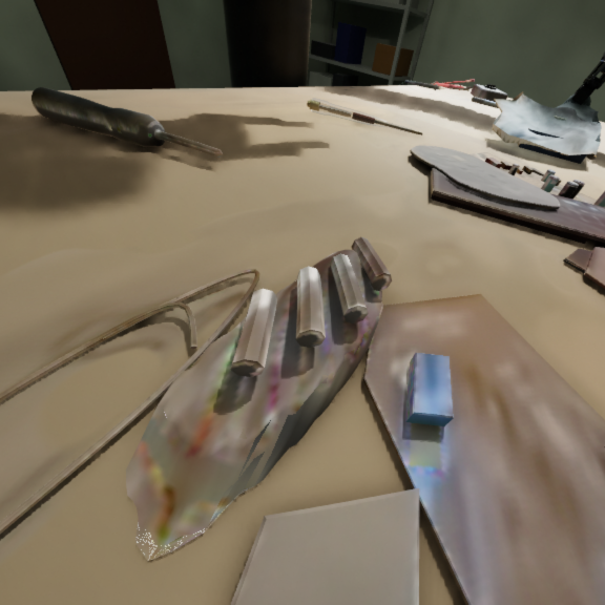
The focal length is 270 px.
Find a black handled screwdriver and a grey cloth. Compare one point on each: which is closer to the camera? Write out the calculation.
Black handled screwdriver: at (125, 126), depth ≈ 17.0 cm
Grey cloth: at (527, 115), depth ≈ 36.6 cm
Depths: 17.0 < 36.6
Closer: black handled screwdriver
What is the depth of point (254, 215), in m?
0.142
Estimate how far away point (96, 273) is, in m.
0.098
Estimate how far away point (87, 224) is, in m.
0.117
